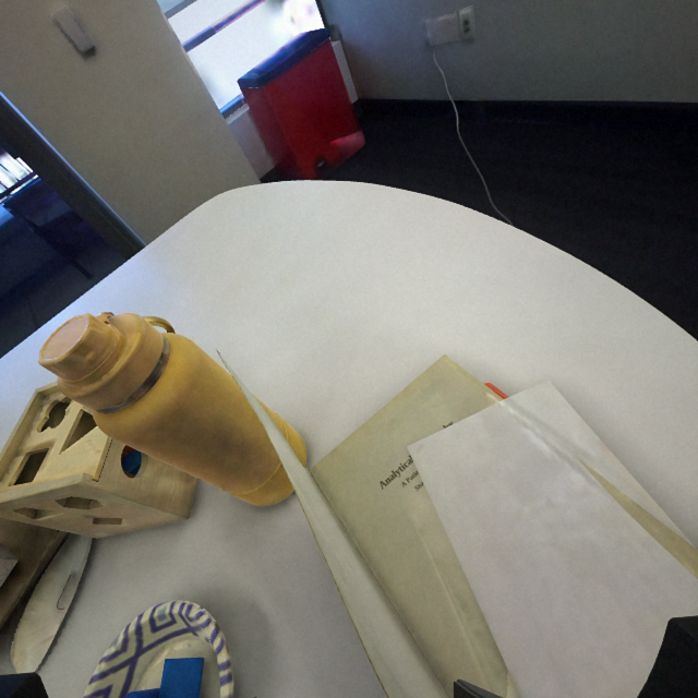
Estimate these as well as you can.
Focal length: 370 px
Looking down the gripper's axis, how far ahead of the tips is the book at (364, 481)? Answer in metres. About 0.210 metres, forward only.
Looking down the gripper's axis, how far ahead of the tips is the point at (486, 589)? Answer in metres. About 0.123 metres, forward only.
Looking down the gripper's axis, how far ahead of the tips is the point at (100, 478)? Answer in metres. About 0.225 metres, forward only.
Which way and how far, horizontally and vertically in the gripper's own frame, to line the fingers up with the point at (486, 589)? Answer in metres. To center the point at (486, 589) on the tool axis, the gripper moves 0.099 metres right and 0.069 metres down.
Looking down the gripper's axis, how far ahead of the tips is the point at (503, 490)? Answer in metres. About 0.161 metres, forward only.
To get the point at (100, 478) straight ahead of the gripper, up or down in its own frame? In the tool frame, the vertical direction toward the point at (100, 478) is down.
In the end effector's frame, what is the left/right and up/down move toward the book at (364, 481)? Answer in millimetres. The gripper should go 21 millimetres right and 33 millimetres down.
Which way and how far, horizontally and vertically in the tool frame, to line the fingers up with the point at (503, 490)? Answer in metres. The in-plane displacement from the gripper axis to the point at (503, 490) amounts to 0.125 metres right and 0.017 metres down.
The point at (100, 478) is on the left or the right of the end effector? Left, as far as I can tell.
